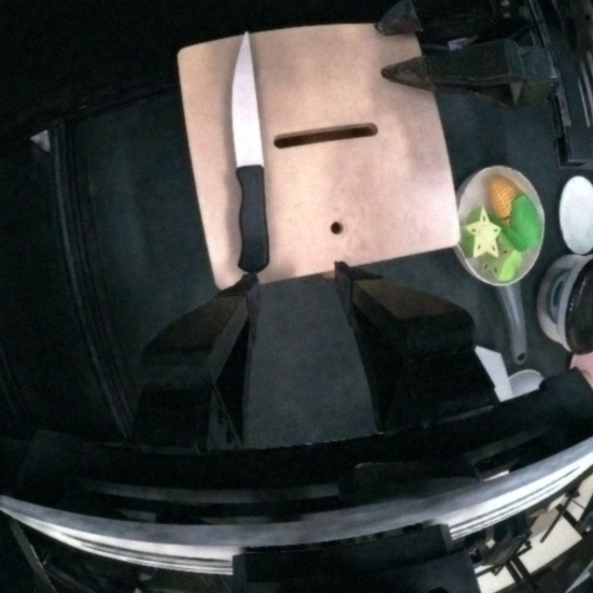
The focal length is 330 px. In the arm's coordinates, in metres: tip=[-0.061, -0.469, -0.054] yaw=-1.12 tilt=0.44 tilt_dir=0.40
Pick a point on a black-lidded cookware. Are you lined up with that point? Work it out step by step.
Black-lidded cookware: at (590, 328)
Spot straight below the gripper: (293, 267)
Error right in the image ≈ 0.321 m
Error up in the image ≈ -0.103 m
Image right, in the arm's axes = (cos(yaw), sin(yaw)) = (cos(-1.12), sin(-1.12)) = (0.436, -0.900)
Image up, in the arm's axes = (-sin(yaw), cos(yaw)) = (0.900, 0.436)
Move = error right × image right + error up × image up = 0.321 × (0.436, -0.900) + (-0.103) × (0.900, 0.436) = (0.047, -0.334) m
Goal = tip + move = (-0.061, -0.469) + (0.047, -0.334) = (-0.014, -0.803) m
Distance to move = √(0.047² + (-0.334)²) = 0.337 m
Lined up (within 0.02 m)? 0.337 ≥ 0.02, so no
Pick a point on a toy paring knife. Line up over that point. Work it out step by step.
Toy paring knife: at (246, 104)
Spot straight below the gripper: (293, 267)
Error right in the image ≈ -0.017 m
Error up in the image ≈ 0.089 m
Image right, in the arm's axes = (cos(yaw), sin(yaw)) = (cos(-1.12), sin(-1.12)) = (0.436, -0.900)
Image up, in the arm's axes = (-sin(yaw), cos(yaw)) = (0.900, 0.436)
Move = error right × image right + error up × image up = -0.017 × (0.436, -0.900) + 0.089 × (0.900, 0.436) = (0.073, 0.054) m
Goal = tip + move = (-0.061, -0.469) + (0.073, 0.054) = (0.012, -0.415) m
Distance to move = √(0.073² + 0.054²) = 0.091 m
Already lined up (within 0.02 m)? 0.091 ≥ 0.02, so no
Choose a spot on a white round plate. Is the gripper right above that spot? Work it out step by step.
White round plate: at (572, 203)
Spot straight below the gripper: (293, 267)
Error right in the image ≈ 0.359 m
Error up in the image ≈ 0.033 m
Image right, in the arm's axes = (cos(yaw), sin(yaw)) = (cos(-1.12), sin(-1.12)) = (0.436, -0.900)
Image up, in the arm's axes = (-sin(yaw), cos(yaw)) = (0.900, 0.436)
Move = error right × image right + error up × image up = 0.359 × (0.436, -0.900) + 0.033 × (0.900, 0.436) = (0.186, -0.309) m
Goal = tip + move = (-0.061, -0.469) + (0.186, -0.309) = (0.125, -0.778) m
Distance to move = √(0.186² + (-0.309)²) = 0.361 m
Lined up (within 0.02 m)? 0.361 ≥ 0.02, so no
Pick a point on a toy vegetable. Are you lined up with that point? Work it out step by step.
Toy vegetable: at (517, 225)
Spot straight below the gripper: (293, 267)
Error right in the image ≈ 0.216 m
Error up in the image ≈ 0.010 m
Image right, in the arm's axes = (cos(yaw), sin(yaw)) = (cos(-1.12), sin(-1.12)) = (0.436, -0.900)
Image up, in the arm's axes = (-sin(yaw), cos(yaw)) = (0.900, 0.436)
Move = error right × image right + error up × image up = 0.216 × (0.436, -0.900) + 0.010 × (0.900, 0.436) = (0.103, -0.190) m
Goal = tip + move = (-0.061, -0.469) + (0.103, -0.190) = (0.042, -0.659) m
Distance to move = √(0.103² + (-0.190)²) = 0.216 m
Lined up (within 0.02 m)? 0.216 ≥ 0.02, so no
